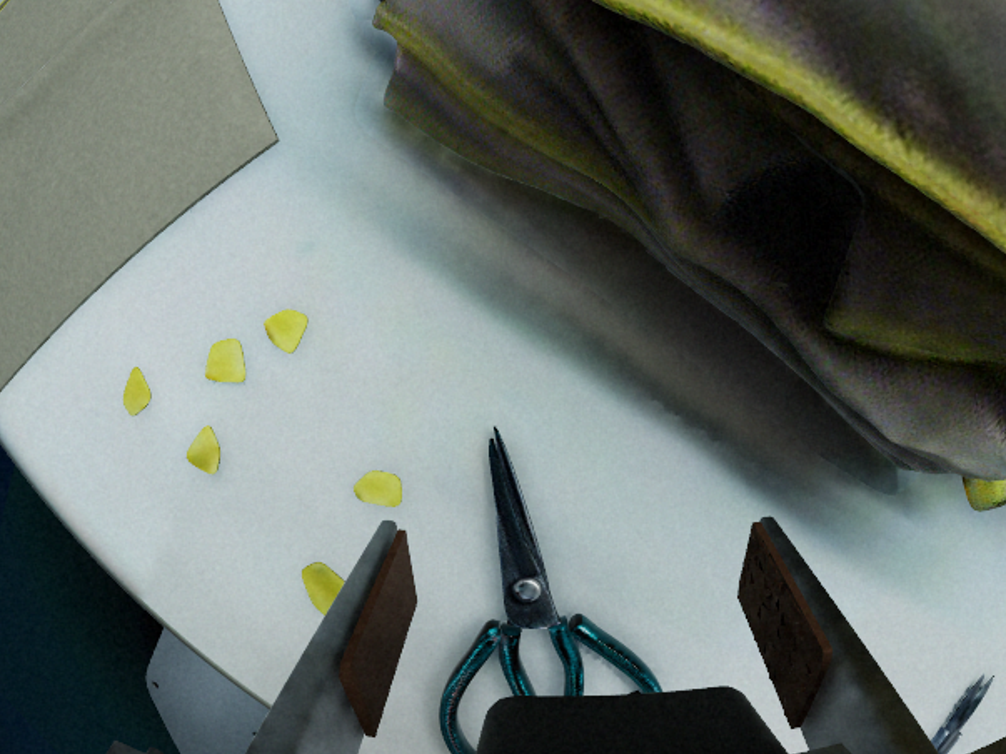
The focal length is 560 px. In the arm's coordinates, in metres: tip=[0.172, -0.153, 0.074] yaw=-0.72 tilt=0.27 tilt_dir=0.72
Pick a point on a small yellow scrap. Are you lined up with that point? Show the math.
Small yellow scrap: pixel (377, 486)
Where the gripper would land: (564, 490)
Gap right in the picture ≈ -0.074 m
Gap up in the picture ≈ 0.001 m
Picture right, in the arm's axes = (cos(yaw), sin(yaw)) = (cos(-0.72), sin(-0.72)) = (0.752, -0.659)
Picture up, in the arm's axes = (-sin(yaw), cos(yaw)) = (0.659, 0.752)
Move = gap right * picture right + gap up * picture up = -0.074 * (0.752, -0.659) + 0.001 * (0.659, 0.752) = (-0.055, 0.050) m
Goal = tip + move = (0.172, -0.153) + (-0.055, 0.050) = (0.117, -0.103) m
Length of the move = sqrt((-0.055)^2 + 0.050^2) = 0.074 m
Lined up (within 0.02 m)? 0.074 >= 0.02, so no
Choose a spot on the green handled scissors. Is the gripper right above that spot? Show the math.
Green handled scissors: pixel (529, 606)
Where the gripper would land: (564, 490)
Gap right in the picture ≈ -0.014 m
Gap up in the picture ≈ -0.046 m
Picture right, in the arm's axes = (cos(yaw), sin(yaw)) = (cos(-0.72), sin(-0.72)) = (0.752, -0.659)
Picture up, in the arm's axes = (-sin(yaw), cos(yaw)) = (0.659, 0.752)
Move = gap right * picture right + gap up * picture up = -0.014 * (0.752, -0.659) + (-0.046) * (0.659, 0.752) = (-0.041, -0.025) m
Goal = tip + move = (0.172, -0.153) + (-0.041, -0.025) = (0.131, -0.178) m
Length of the move = sqrt((-0.041)^2 + (-0.025)^2) = 0.048 m
Lined up (within 0.02 m)? 0.048 >= 0.02, so no
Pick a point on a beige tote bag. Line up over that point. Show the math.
Beige tote bag: pixel (132, 45)
Where the gripper would land: (564, 490)
Gap right in the picture ≈ -0.223 m
Gap up in the picture ≈ 0.207 m
Picture right, in the arm's axes = (cos(yaw), sin(yaw)) = (cos(-0.72), sin(-0.72)) = (0.752, -0.659)
Picture up, in the arm's axes = (-sin(yaw), cos(yaw)) = (0.659, 0.752)
Move = gap right * picture right + gap up * picture up = -0.223 * (0.752, -0.659) + 0.207 * (0.659, 0.752) = (-0.031, 0.303) m
Goal = tip + move = (0.172, -0.153) + (-0.031, 0.303) = (0.141, 0.150) m
Length of the move = sqrt((-0.031)^2 + 0.303^2) = 0.305 m
Lined up before moving (within 0.02 m)? 0.305 >= 0.02, so no
